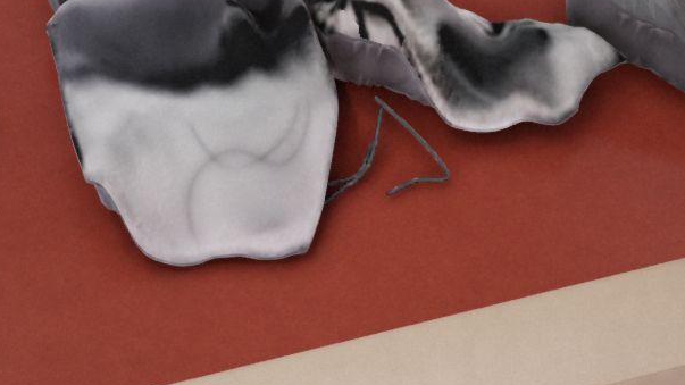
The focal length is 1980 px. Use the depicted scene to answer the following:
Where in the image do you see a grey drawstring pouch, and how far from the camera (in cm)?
[192, 165], 92.5 cm

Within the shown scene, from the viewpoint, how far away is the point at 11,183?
3.125 ft

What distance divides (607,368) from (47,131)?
294mm

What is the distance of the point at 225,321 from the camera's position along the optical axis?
0.917 metres

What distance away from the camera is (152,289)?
0.924 m

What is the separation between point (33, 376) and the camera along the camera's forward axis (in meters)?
0.897

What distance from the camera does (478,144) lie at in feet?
3.205

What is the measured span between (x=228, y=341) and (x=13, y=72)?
18.7cm

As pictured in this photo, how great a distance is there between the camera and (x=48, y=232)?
939 mm

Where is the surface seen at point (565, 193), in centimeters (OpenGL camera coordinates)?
(10.8, -0.1, -96.4)

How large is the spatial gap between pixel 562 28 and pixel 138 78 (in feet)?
0.691

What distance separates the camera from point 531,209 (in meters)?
0.958

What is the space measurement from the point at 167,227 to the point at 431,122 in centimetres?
14.8

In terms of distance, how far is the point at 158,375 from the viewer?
90.0 centimetres

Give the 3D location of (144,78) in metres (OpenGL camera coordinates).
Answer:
(-0.093, 0.053, -0.926)
